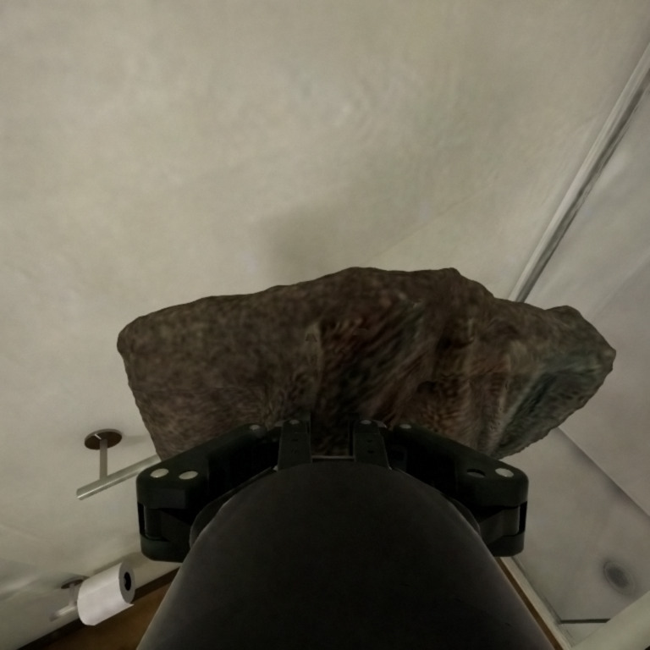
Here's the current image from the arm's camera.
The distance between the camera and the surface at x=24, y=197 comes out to 311mm.
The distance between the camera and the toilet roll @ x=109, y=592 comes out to 874mm.
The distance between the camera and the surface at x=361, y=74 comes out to 366mm.
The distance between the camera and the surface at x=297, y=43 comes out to 322mm.
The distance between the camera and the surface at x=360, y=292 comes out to 183mm.
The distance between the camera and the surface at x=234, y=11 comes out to 287mm.
